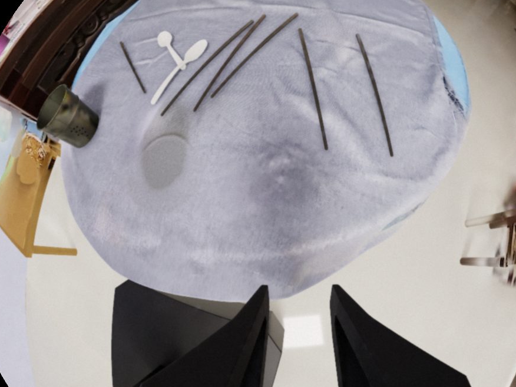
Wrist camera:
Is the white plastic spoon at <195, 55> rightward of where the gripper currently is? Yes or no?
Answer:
no
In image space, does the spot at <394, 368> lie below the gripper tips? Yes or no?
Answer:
yes
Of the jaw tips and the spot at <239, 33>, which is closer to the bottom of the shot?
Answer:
the jaw tips
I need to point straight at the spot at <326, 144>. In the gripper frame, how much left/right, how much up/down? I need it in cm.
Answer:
3.9 cm to the right, 3.9 cm up
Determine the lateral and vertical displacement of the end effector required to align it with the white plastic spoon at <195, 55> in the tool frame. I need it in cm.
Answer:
17.7 cm to the left, 19.5 cm up
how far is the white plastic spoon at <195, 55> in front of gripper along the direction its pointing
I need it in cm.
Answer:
32.5 cm
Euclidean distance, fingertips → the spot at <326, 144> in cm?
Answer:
22.3 cm
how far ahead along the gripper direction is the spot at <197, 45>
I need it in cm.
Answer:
33.0 cm
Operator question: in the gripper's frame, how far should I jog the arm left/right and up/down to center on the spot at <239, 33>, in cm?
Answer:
10.1 cm to the left, 23.3 cm up
